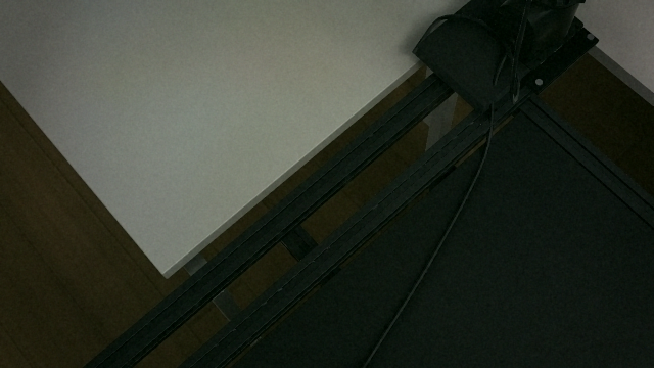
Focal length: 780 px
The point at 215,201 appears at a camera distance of 97.4 centimetres.
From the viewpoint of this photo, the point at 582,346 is 88.6 centimetres away.
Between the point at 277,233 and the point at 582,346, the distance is 37.2 centimetres.
